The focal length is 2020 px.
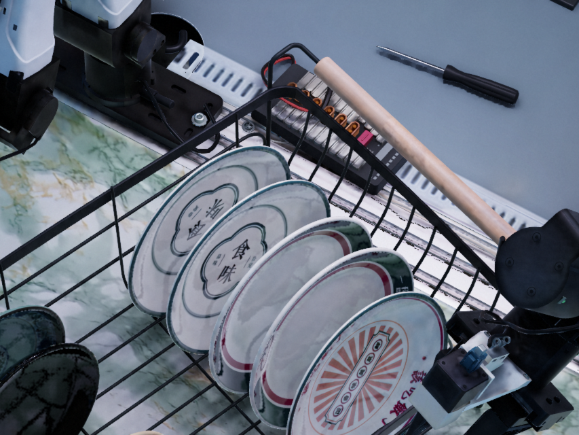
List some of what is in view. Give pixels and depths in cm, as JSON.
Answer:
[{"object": "black wire dish rack", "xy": [440, 172], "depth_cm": 164.3}, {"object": "black screwdriver", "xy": [448, 73], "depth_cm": 194.4}]

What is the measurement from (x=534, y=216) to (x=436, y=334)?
22.7 cm

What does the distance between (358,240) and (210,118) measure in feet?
0.808

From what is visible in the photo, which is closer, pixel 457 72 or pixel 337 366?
pixel 337 366

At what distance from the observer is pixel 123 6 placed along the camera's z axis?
69.50 inches

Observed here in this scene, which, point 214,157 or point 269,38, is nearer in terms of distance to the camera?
point 214,157

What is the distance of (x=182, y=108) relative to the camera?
1.903 metres

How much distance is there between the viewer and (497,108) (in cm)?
194.1

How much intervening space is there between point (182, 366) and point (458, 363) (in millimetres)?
423

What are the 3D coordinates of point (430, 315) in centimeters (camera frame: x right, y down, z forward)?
(11.7, 8.1, 167.6)

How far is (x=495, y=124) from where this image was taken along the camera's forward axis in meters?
1.929

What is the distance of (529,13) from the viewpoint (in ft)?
6.597

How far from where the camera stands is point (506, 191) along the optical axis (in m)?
1.886

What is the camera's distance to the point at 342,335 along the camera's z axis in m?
1.612

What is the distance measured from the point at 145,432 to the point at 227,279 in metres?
0.203

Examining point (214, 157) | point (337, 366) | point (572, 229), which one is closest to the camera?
point (572, 229)

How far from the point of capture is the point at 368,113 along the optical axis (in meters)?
1.674

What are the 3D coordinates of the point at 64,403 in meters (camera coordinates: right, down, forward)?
(-0.187, 0.154, 1.676)
